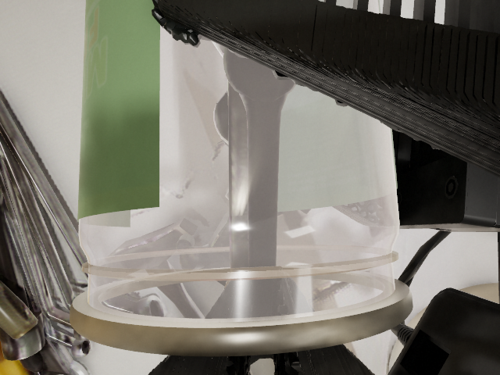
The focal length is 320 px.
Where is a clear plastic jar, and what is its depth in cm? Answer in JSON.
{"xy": [188, 234], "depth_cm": 5.2}
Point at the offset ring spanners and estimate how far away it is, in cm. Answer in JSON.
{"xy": [69, 233], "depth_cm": 24.2}
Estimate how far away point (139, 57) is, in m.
0.059
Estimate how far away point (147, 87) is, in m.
0.057
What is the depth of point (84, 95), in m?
0.072
